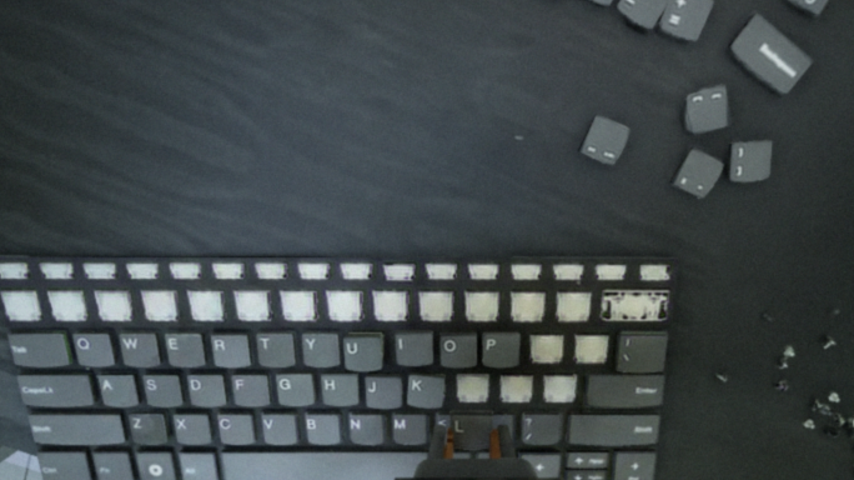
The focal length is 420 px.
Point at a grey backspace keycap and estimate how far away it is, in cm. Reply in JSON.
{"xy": [780, 66], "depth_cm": 15.3}
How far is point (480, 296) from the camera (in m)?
0.172
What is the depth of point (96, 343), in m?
0.174
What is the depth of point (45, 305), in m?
0.173
